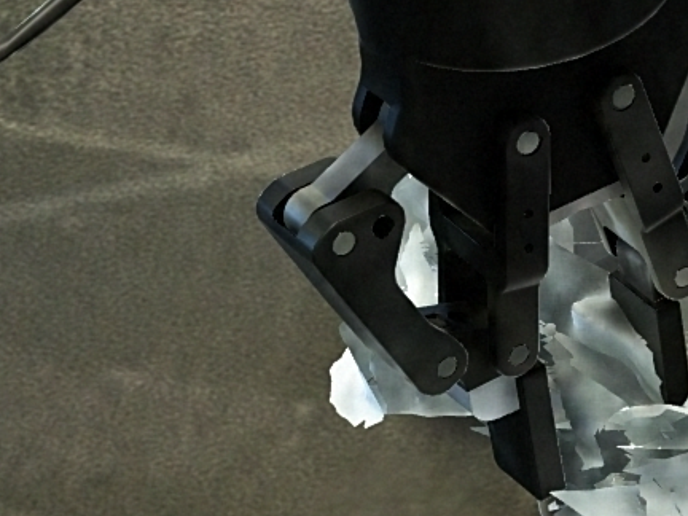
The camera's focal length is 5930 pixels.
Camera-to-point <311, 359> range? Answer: 2.86m
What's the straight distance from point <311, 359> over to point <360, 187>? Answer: 1.55m
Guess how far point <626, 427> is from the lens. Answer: 1.36m
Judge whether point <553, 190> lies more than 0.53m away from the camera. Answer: yes
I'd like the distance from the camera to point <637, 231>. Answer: 1.35m
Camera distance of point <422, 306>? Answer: 1.35m
